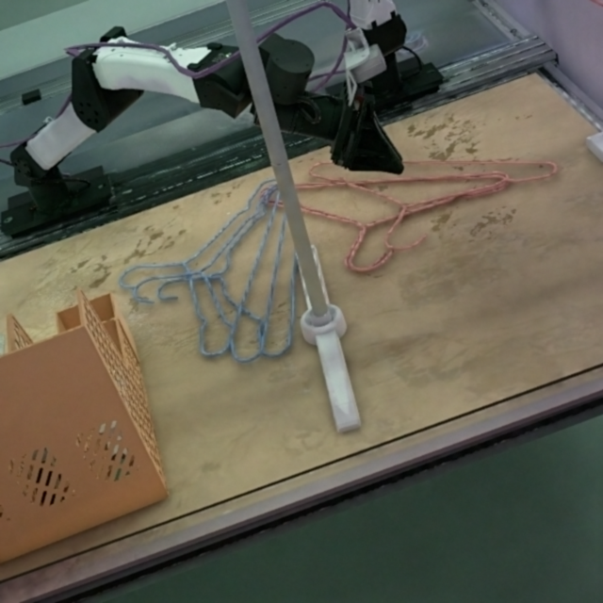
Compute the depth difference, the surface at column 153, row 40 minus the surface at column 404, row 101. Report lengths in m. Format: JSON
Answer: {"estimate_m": 0.49}
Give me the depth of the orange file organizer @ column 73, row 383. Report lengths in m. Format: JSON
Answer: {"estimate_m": 1.11}
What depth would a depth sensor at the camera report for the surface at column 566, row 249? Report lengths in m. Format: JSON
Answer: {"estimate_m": 1.41}
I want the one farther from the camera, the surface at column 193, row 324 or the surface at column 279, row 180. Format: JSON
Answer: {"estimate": "surface at column 193, row 324"}
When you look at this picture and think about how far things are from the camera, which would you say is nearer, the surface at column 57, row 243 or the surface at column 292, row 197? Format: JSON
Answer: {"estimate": "surface at column 292, row 197"}
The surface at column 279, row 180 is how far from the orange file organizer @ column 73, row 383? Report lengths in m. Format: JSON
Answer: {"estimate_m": 0.35}
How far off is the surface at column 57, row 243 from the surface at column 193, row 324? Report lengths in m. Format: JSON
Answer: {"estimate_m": 0.39}
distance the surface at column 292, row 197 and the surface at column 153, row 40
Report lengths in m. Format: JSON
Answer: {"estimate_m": 1.18}
